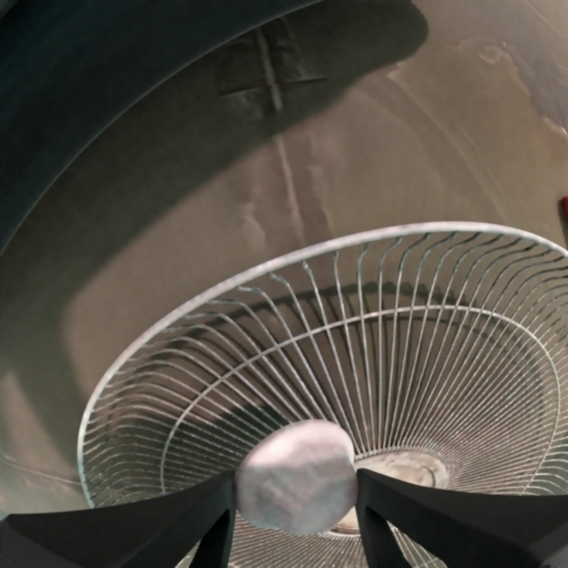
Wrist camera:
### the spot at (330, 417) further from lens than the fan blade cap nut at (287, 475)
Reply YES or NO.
YES

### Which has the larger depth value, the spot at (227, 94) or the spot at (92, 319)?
the spot at (92, 319)

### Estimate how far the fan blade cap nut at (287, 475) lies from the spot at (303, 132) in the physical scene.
roughly 5.9 in

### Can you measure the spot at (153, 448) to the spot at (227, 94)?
roughly 8.6 in

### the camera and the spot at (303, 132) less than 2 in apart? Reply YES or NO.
NO

